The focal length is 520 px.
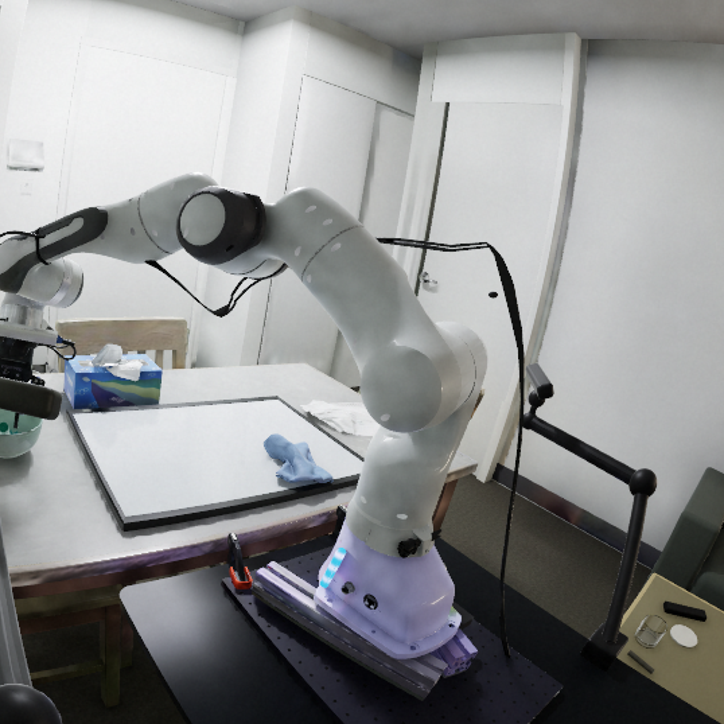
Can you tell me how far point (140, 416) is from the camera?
1.104 metres

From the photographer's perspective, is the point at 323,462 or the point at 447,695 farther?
the point at 323,462

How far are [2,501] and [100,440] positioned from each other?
275 mm

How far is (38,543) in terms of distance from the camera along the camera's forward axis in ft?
2.116

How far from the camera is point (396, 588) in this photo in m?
0.622

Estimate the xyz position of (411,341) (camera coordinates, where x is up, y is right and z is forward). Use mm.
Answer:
(21, 51, 542)

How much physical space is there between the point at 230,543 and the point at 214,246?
1.531 ft

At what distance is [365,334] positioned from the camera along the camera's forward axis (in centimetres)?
58.5

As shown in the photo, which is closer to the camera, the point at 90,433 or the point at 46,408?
the point at 46,408

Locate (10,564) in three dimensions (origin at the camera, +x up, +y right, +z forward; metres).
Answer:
(-0.306, -0.477, 0.580)

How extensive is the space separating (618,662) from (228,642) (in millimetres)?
633

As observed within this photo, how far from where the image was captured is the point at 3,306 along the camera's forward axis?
0.787 m

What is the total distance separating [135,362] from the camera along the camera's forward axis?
1166 mm

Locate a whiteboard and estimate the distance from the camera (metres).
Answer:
[154, 450], 0.984 metres

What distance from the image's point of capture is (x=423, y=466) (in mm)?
627

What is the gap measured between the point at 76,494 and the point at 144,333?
2.509 feet

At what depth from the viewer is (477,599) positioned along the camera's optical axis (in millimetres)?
839
